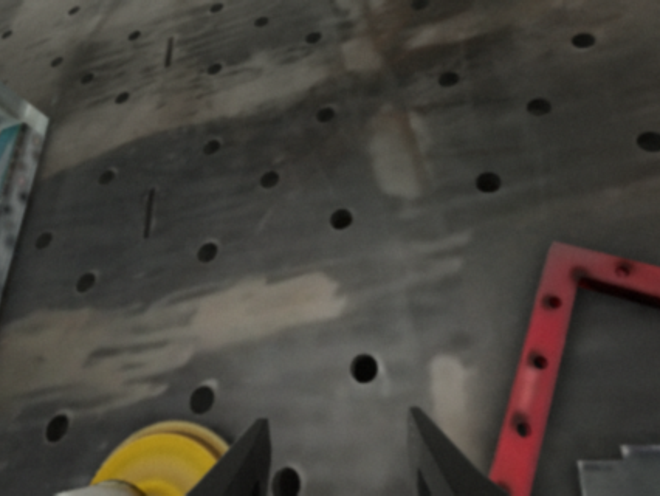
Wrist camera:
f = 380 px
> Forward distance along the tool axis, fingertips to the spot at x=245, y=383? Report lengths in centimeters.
10.4
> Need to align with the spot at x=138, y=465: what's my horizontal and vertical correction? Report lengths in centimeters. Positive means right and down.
(-10.7, +9.1)
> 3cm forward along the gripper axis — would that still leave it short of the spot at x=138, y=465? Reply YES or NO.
YES
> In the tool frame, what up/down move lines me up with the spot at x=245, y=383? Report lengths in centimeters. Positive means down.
+6.8
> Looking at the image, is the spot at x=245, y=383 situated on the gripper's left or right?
left
